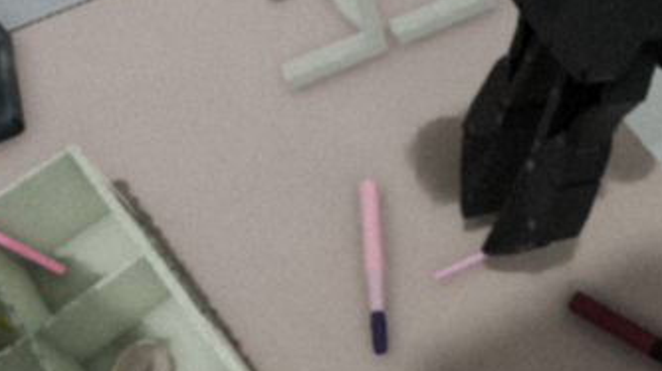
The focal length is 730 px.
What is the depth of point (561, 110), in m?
0.305
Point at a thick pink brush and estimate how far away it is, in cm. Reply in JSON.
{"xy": [371, 201], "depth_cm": 43.2}
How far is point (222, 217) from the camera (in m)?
0.455
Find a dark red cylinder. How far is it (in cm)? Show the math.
Pixel: (609, 316)
Edge pixels: (571, 298), (653, 346)
Span in the image = √((653 − 571)² + (346 − 298)²) = 95 px
True span ≈ 4.7 cm
Depth = focal length × true span / span in the image = 730 × 4.7 / 95 = 36.1 cm
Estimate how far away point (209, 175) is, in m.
0.473
